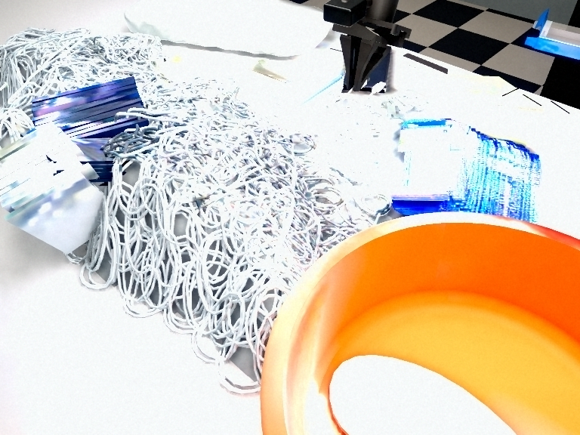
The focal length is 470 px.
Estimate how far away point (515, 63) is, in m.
2.290
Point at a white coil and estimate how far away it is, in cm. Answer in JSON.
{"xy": [322, 187], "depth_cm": 63.0}
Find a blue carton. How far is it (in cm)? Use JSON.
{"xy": [490, 177], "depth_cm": 61.7}
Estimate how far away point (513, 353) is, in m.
0.455
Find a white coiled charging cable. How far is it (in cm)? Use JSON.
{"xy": [356, 106], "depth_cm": 66.2}
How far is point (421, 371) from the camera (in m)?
0.431
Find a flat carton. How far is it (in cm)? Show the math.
Pixel: (423, 146)
Edge pixels: (404, 161), (465, 161)
Apparent size = 465 - 404 = 61 px
Real size ≈ 7.9 cm
Depth = focal length * real size / apparent size = 470 * 7.9 / 61 = 60.9 cm
